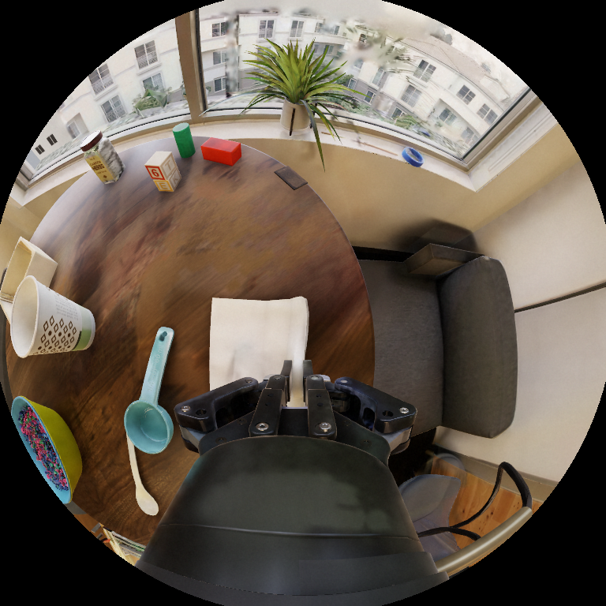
**What's the distance from my viewpoint to the blue scoop seen at (x=149, y=422)?**
18.5 centimeters

**Could you check if the potted green plant seen at (x=293, y=68) is closer to the camera than 20 centimeters? (yes/no)**
no

**Please determine how far apart the white paper cup seen at (x=59, y=316) and the off-white spoon seen at (x=132, y=459) are.**
19.7 centimeters

**How much distance separates the camera from the spice jar seen at (x=114, y=170)?**
22.1 centimeters

**Could you estimate how far the white paper cup seen at (x=59, y=316) is from the camera?**
12.4 centimeters

